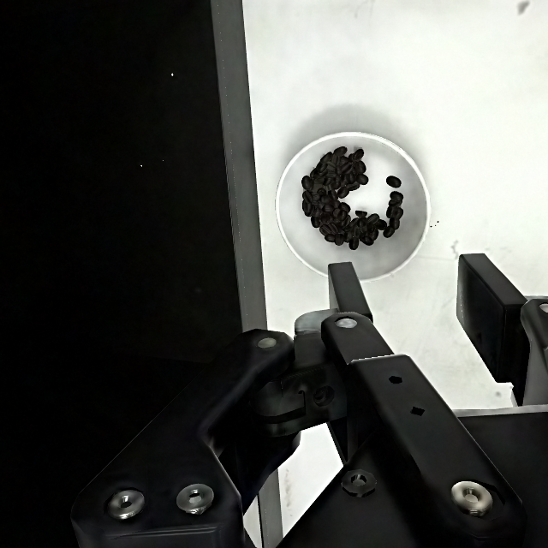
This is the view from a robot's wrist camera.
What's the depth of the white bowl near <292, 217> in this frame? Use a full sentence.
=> The z-distance from the camera to the white bowl near <292, 217> is 17.7 in.
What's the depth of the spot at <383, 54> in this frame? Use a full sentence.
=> The z-distance from the camera to the spot at <383, 54> is 16.2 in.
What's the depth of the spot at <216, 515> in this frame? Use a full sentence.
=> The z-distance from the camera to the spot at <216, 515> is 3.0 in.
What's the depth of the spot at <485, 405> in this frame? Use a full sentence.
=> The z-distance from the camera to the spot at <485, 405> is 19.4 in.
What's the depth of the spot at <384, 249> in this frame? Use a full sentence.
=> The z-distance from the camera to the spot at <384, 249> is 17.7 in.
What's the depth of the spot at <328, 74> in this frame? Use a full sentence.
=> The z-distance from the camera to the spot at <328, 74> is 16.9 in.
